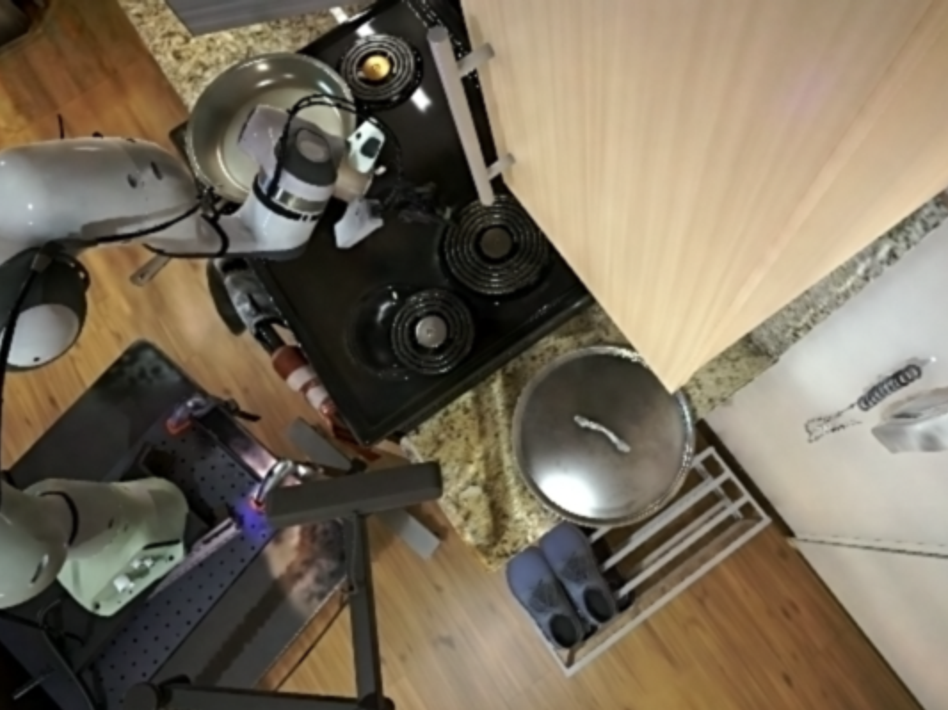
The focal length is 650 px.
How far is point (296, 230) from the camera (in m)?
0.92
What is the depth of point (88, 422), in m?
1.18
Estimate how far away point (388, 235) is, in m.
1.19
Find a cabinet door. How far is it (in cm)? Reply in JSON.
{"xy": [683, 112], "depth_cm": 25.1}
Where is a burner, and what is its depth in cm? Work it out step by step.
Pixel: (433, 333)
Edge pixels: (391, 331), (474, 331)
Apparent size = 474 - 391 = 83 px
Actual size ≈ 15.0 cm
Distance = focal length * actual size / apparent size = 650 * 15.0 / 83 = 117.5 cm
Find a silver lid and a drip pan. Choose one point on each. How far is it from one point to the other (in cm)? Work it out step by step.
Silver lid: pixel (589, 465), depth ≈ 110.2 cm
Drip pan: pixel (376, 310), depth ≈ 117.6 cm
Gap in the image plane ≈ 46.6 cm
Depth gap = 117.6 - 110.2 = 7.4 cm
Distance = sqrt(gap in the image plane^2 + depth gap^2) = sqrt(46.6^2 + 7.4^2) = 47.2 cm
